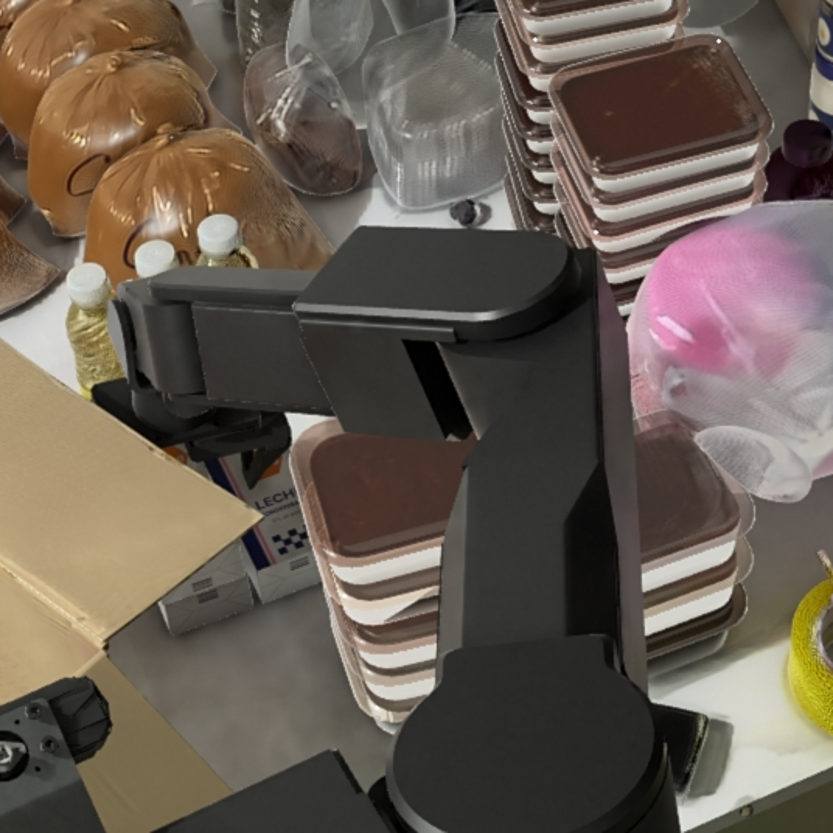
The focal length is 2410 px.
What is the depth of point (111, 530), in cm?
147.8
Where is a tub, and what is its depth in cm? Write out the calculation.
Location: (637, 89)
Edge pixels: (567, 135), (754, 88)
Span in the image = √((754 - 567)² + (135 - 88)²) = 193 px
Real span ≈ 13.8 cm
Distance = focal length · real span / span in the image = 2410 · 13.8 / 193 = 172.3 cm
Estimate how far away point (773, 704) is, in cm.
161.8
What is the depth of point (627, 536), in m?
1.20
